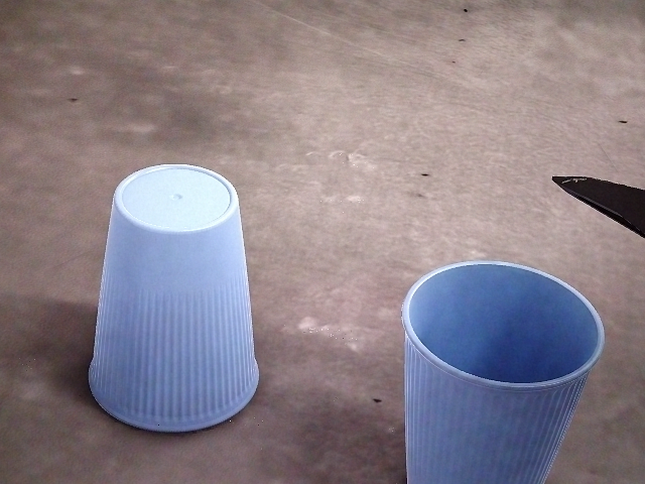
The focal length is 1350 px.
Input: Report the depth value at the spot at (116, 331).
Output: About 61.8cm.
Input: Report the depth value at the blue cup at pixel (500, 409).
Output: About 52.7cm.
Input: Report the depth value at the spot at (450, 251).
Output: About 77.2cm.
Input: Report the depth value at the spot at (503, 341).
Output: About 60.0cm.
